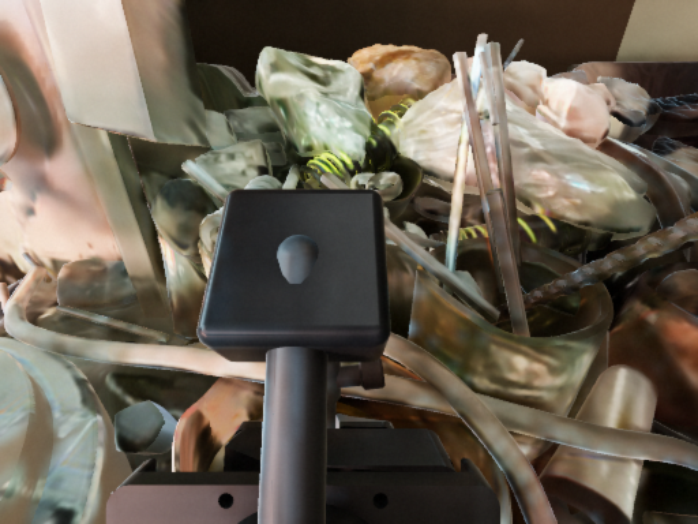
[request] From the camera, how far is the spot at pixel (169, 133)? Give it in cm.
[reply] ~31.8 cm
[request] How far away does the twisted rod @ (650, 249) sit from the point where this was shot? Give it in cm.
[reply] ~21.5 cm
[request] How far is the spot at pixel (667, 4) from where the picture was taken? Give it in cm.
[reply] ~75.7 cm
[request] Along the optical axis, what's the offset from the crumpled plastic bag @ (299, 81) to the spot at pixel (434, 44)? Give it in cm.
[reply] ~38.8 cm
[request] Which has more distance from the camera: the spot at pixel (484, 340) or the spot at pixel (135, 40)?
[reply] the spot at pixel (135, 40)
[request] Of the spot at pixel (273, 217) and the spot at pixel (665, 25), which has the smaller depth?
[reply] the spot at pixel (273, 217)
